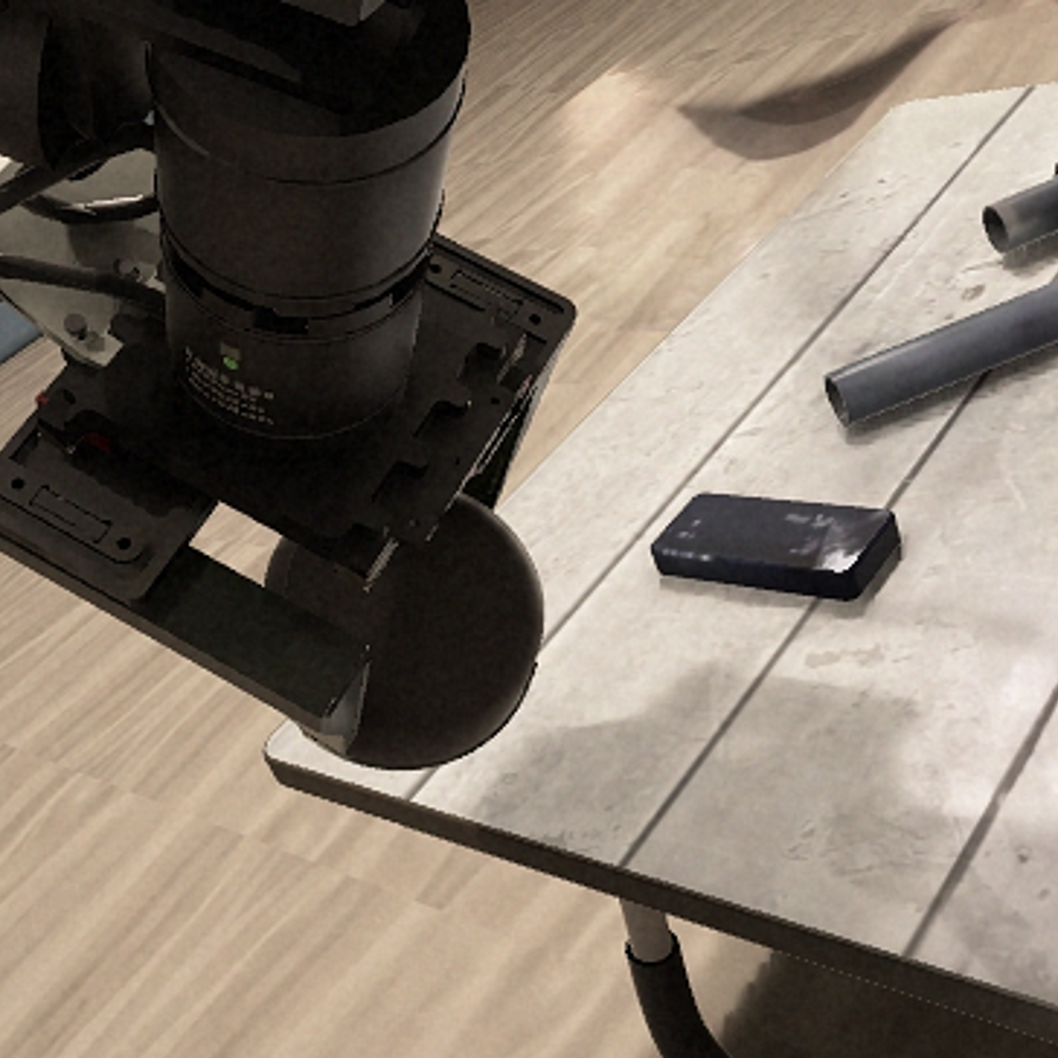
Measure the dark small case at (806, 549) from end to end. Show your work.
Real span: about 8.9 cm
Edges: (657, 535), (889, 557)
Apparent span = sqrt((889 - 657)^2 + (557 - 535)^2) = 233 px
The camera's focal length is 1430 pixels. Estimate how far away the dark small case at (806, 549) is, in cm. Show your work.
Depth = focal length * real span / apparent span = 1430 * 8.9 / 233 = 54.6 cm
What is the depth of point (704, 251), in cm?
156.1
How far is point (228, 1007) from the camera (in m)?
0.89
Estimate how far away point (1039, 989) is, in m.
0.36
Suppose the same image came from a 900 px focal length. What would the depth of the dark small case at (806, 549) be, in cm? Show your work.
Depth = focal length * real span / apparent span = 900 * 8.9 / 233 = 34.4 cm
